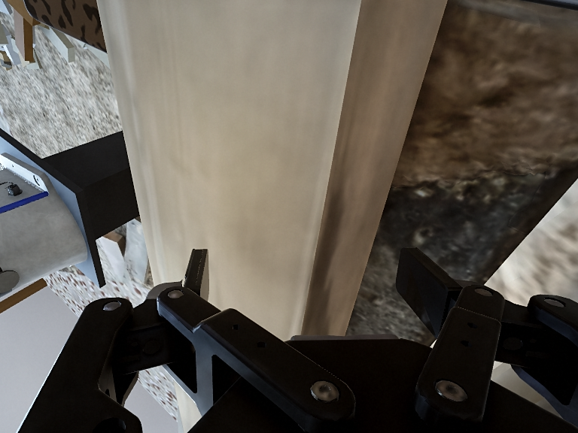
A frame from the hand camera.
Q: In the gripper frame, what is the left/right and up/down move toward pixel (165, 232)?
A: Left 80 millimetres, then down 14 millimetres
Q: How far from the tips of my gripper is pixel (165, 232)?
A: 106 millimetres
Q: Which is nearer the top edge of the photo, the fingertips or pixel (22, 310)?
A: The fingertips
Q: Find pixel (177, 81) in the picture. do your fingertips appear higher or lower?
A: Lower
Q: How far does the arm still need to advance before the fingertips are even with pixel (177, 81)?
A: 12 millimetres
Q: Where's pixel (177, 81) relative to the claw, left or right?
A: Left
